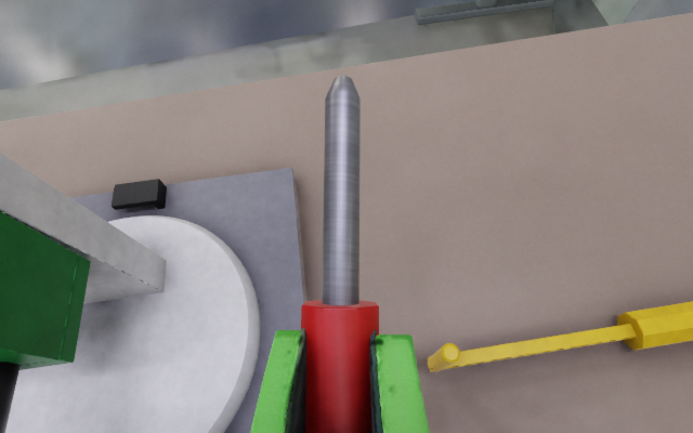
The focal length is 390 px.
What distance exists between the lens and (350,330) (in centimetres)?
7.6

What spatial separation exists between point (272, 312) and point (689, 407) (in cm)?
18.9

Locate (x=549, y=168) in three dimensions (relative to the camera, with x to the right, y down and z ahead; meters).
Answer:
(0.119, -0.028, 0.230)

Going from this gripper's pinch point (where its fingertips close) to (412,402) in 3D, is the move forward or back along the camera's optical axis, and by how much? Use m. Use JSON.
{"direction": "back", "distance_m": 0.020}

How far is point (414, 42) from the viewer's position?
154.6cm

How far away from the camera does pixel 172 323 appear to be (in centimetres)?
17.4

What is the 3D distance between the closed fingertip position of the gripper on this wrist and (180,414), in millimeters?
108

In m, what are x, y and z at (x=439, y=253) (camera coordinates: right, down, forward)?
(0.049, 0.020, 0.210)

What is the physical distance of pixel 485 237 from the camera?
21.3cm

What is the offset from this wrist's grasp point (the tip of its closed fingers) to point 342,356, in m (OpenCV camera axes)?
(0.001, -0.007, -0.008)

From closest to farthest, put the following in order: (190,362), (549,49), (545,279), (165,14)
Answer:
(190,362), (545,279), (549,49), (165,14)

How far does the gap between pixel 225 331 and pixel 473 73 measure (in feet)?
0.731

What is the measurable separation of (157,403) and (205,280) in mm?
52

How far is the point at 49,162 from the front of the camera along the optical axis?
247 millimetres

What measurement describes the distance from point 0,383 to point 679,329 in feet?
0.815

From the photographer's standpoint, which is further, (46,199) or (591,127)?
(591,127)

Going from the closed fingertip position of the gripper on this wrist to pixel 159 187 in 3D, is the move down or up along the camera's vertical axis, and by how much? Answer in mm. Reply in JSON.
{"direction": "up", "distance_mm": 50}

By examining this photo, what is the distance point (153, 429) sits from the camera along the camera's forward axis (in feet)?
0.511

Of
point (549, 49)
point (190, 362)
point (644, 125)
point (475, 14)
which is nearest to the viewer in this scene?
point (190, 362)

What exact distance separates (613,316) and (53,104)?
1837 mm

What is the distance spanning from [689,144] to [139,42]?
1.855 meters

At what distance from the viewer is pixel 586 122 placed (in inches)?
9.60

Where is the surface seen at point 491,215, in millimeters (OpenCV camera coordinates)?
(80, 0, 218)

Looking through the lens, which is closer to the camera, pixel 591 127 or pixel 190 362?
pixel 190 362

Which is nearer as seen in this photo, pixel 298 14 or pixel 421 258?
pixel 421 258

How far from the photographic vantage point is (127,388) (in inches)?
6.42

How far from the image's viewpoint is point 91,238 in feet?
0.456
